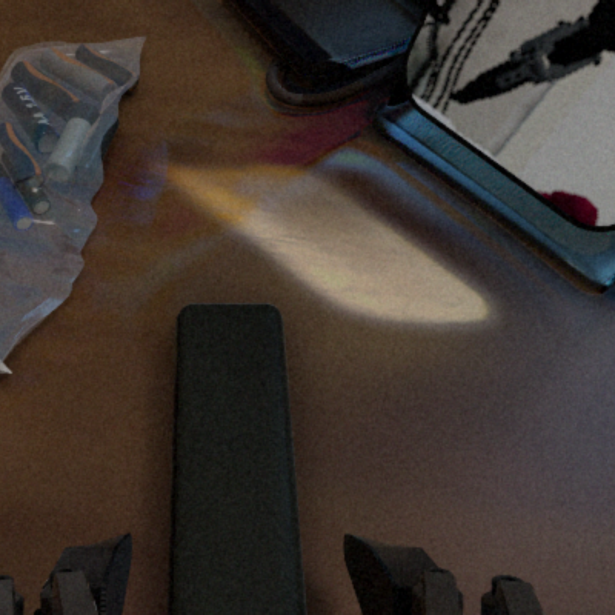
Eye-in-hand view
Q: Which direction along the image's vertical axis must the gripper shift to point at the black remote control near (246, 377)?
A: Up.
Q: To grab the looped cable near (274, 89), do I steer left or right?
A: Right.
Q: Left or right: which way must the jaws travel to line up with point (589, 169)?
A: Right.
Q: Relative to my fingertips, how far to the side is the black remote control near (246, 377), in cm?
A: Right: 0.7 centimetres.
Q: Sideways, where's point (275, 382) compared to the fingertips, in cm?
A: Right: 1.8 centimetres.
